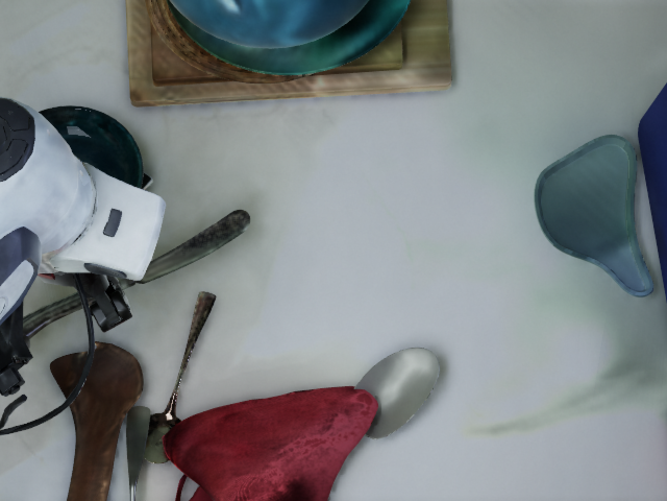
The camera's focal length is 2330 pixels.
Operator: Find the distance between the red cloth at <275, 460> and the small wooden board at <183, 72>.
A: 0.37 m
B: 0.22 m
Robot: A
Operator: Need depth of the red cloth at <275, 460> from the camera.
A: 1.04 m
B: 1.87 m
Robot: B
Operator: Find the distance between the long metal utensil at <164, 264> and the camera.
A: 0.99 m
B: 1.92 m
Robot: B
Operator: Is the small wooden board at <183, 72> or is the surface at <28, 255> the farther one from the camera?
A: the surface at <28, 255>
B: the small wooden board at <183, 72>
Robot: B
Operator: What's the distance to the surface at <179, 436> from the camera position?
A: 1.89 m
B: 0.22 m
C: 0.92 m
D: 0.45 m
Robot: A
